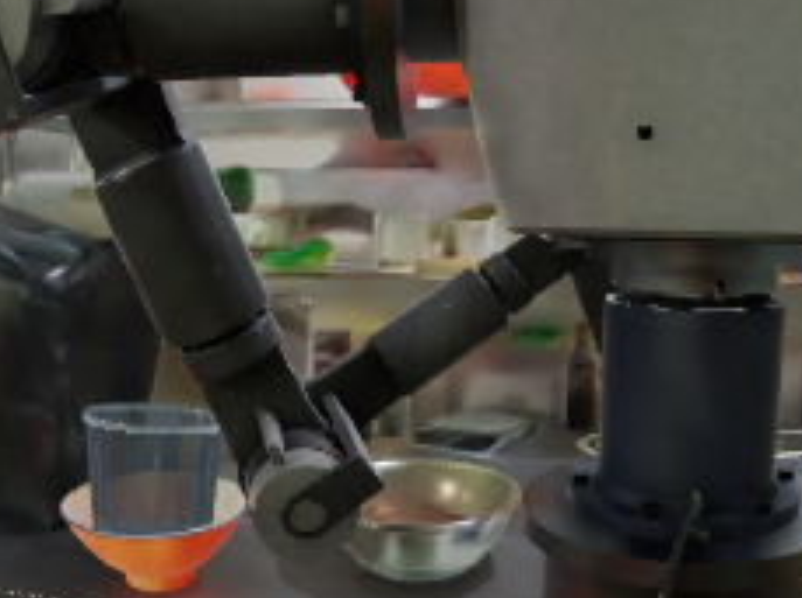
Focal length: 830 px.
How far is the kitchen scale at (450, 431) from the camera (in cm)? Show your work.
Physical size ≈ 20.3 cm
Opposite edges: (413, 433), (528, 433)
Size in pixels = 528 − 413 = 115 px
Depth = focal length × physical size ÷ size in pixels = 830 × 20.3 ÷ 115 = 146.5 cm
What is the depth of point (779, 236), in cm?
35.1
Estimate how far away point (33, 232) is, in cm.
94.3
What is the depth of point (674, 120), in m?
0.344
